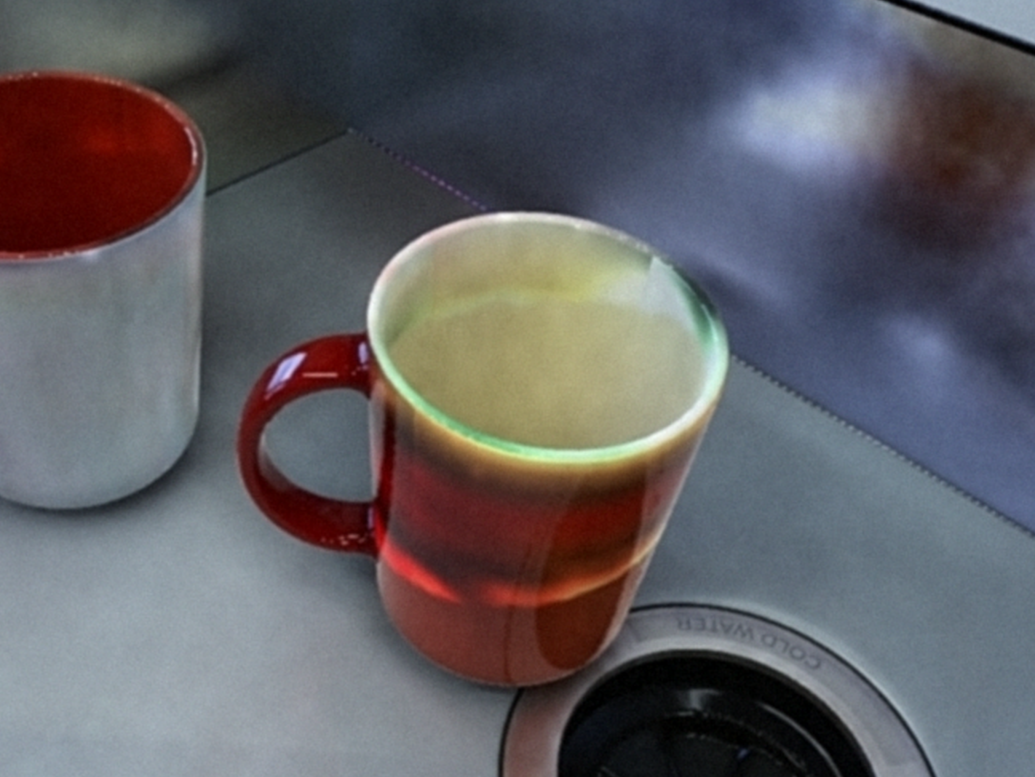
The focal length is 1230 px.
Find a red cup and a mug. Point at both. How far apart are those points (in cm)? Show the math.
Red cup: at (588, 426), depth ≈ 36.2 cm
Mug: at (101, 176), depth ≈ 37.8 cm
Gap across the image ≈ 16.6 cm
Depth gap = 37.8 - 36.2 = 1.6 cm
Straight-line distance = √(gap across the image² + depth gap²) = √(16.6² + 1.6²) = 16.7 cm
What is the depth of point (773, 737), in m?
0.361
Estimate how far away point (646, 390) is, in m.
0.337
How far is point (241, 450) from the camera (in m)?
0.319
